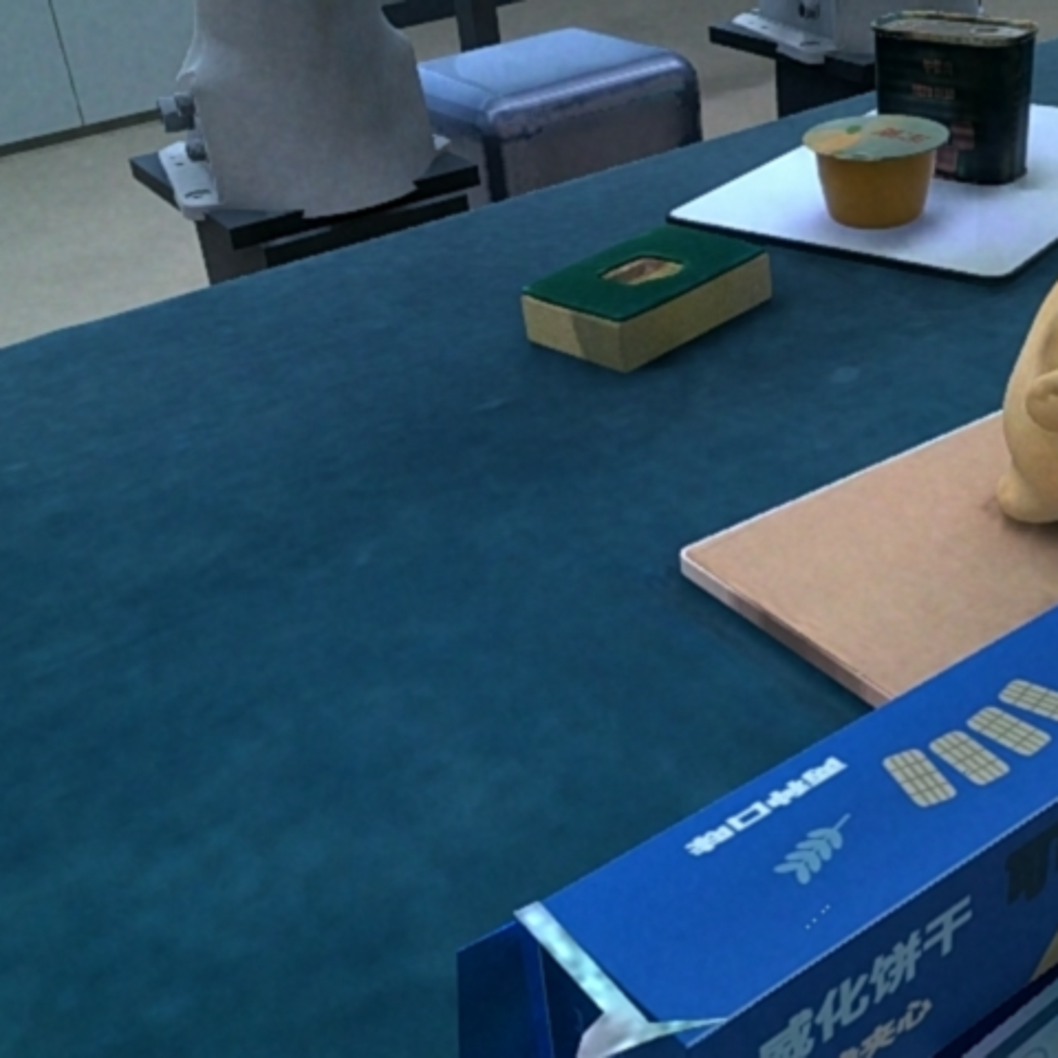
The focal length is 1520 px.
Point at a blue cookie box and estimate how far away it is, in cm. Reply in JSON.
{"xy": [840, 951], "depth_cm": 28.4}
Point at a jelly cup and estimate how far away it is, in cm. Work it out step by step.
Position in the image: (882, 197)
Endpoints: (822, 191), (930, 187)
Apparent span = √((930 − 822)² + (191 − 187)²) = 108 px
Real span ≈ 6.0 cm
Distance = focal length × real span ÷ apparent span = 1520 × 6.0 ÷ 108 = 84.4 cm
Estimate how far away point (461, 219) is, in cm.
94.1
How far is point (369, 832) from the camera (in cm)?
46.0
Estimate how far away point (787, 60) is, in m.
1.22
